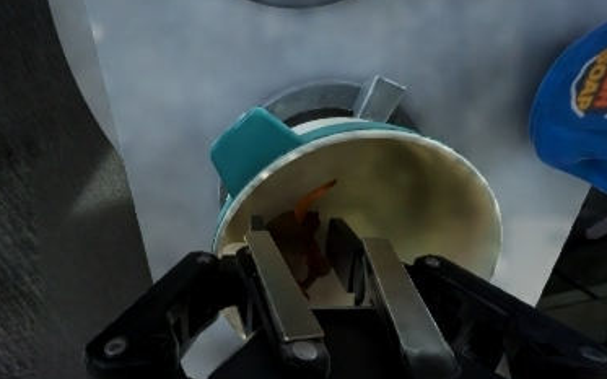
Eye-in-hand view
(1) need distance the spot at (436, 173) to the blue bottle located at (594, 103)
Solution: My estimate is 7.8 cm.
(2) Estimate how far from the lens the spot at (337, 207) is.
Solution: About 19.7 cm from the camera.
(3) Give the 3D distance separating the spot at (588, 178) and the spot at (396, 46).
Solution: Roughly 12.0 cm.
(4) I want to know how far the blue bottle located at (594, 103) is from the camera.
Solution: It's roughly 18.8 cm from the lens.
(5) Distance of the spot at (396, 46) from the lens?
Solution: 20.2 cm, roughly.
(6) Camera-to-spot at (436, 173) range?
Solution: That's 17.4 cm.
